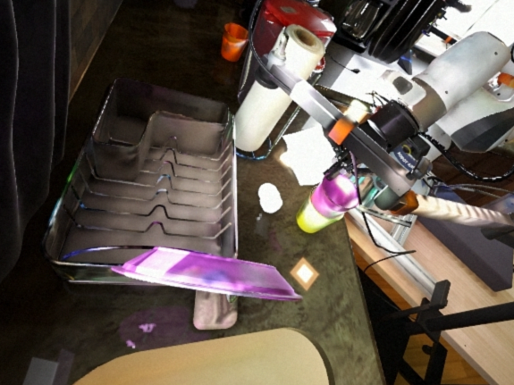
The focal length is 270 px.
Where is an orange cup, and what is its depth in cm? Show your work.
Location: (236, 40)
Edge pixels: (232, 61), (237, 24)
Size in the image = √((237 − 232)² + (61 − 24)²) = 37 px
True size ≈ 11.0 cm
Distance = focal length × true size / size in the image = 270 × 11.0 / 37 = 80.3 cm
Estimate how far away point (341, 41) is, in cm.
127.3
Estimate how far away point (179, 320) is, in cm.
41.8
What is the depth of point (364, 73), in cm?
121.6
